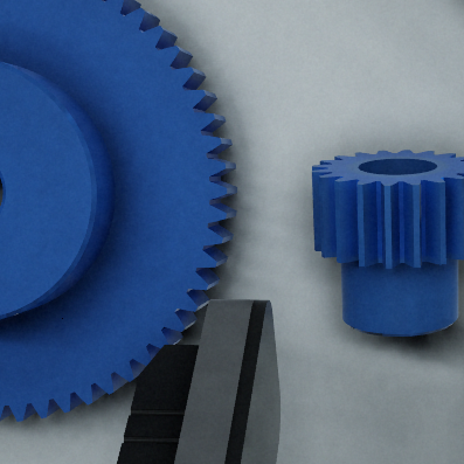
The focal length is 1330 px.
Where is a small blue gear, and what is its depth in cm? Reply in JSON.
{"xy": [429, 206], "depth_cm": 16.4}
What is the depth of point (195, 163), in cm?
17.5
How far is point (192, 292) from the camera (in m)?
0.18
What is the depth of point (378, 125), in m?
0.18
